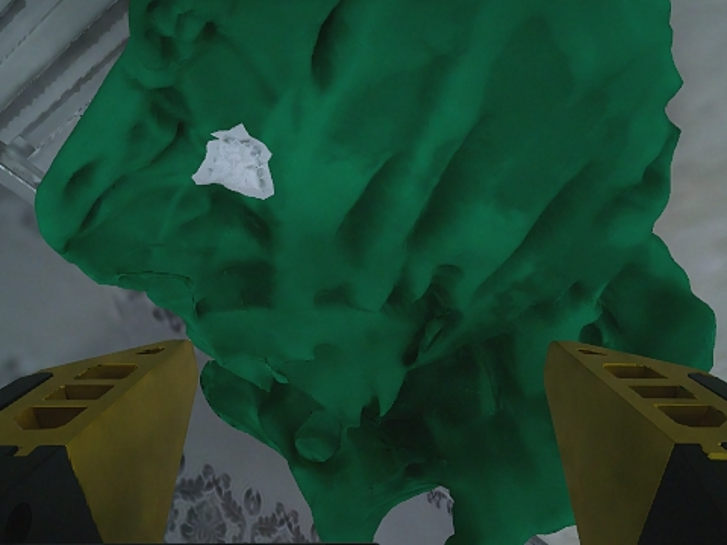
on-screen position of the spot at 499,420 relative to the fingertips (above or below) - Below
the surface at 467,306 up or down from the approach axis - Down
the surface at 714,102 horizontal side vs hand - Right
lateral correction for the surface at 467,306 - Right
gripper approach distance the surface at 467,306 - 7 cm
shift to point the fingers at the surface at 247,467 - Left 7 cm / down 19 cm
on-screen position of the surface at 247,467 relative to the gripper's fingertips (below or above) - Below
